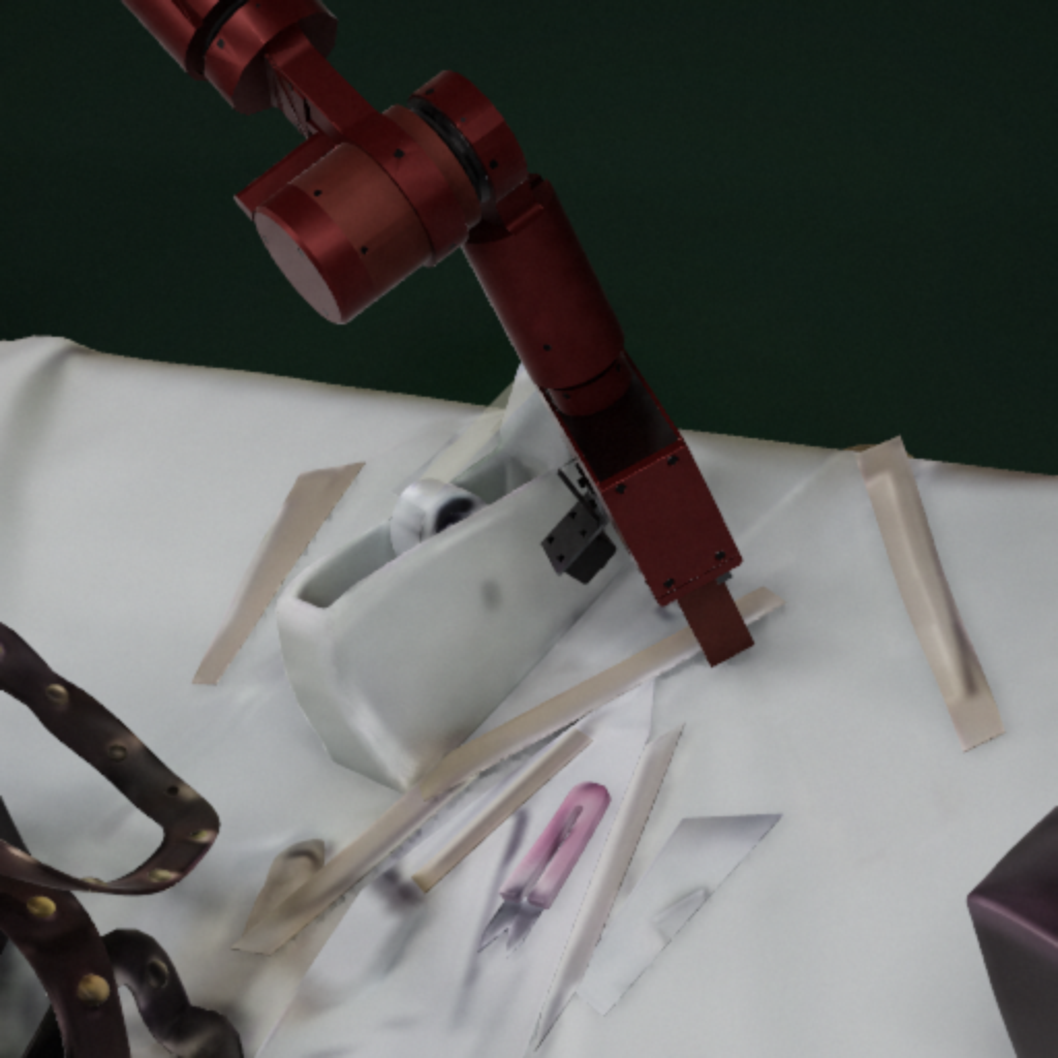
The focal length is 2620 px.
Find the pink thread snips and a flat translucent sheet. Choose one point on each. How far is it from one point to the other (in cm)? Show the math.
Pink thread snips: at (587, 802), depth ≈ 120.3 cm
Flat translucent sheet: at (682, 862), depth ≈ 116.2 cm
Offset across the image ≈ 4.7 cm
Depth offset = 120.3 - 116.2 = 4.1 cm
Straight-line distance = √(offset across the image² + depth offset²) = √(4.7² + 4.1²) = 6.2 cm
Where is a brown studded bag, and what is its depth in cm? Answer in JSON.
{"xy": [48, 703], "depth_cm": 119.0}
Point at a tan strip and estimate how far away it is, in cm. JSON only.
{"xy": [494, 747], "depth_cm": 126.2}
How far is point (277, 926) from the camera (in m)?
1.232
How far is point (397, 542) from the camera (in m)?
1.275
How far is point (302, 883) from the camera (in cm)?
124.7
